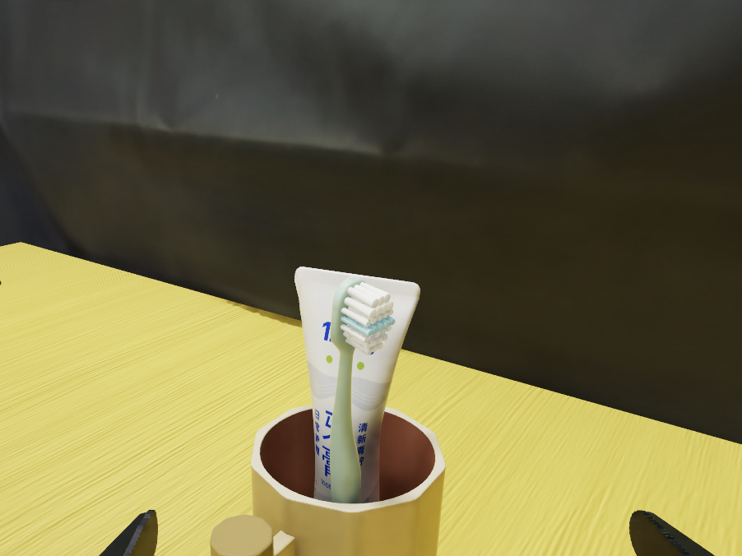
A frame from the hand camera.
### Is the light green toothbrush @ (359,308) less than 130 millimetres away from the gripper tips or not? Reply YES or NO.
YES

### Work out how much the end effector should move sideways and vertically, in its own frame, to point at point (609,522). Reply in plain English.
The alignment correction needed for point (609,522) in the end effector's frame is 163 millimetres right and 186 millimetres down.

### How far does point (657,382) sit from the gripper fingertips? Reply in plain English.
The straight-line distance between the gripper tips and point (657,382) is 448 millimetres.

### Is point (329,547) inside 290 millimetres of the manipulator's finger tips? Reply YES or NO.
YES

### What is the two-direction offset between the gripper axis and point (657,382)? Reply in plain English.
To line the gripper up with point (657,382) in its own frame, it should move 249 millimetres right and 158 millimetres down.

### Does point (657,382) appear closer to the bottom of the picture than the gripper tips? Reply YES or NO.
NO.

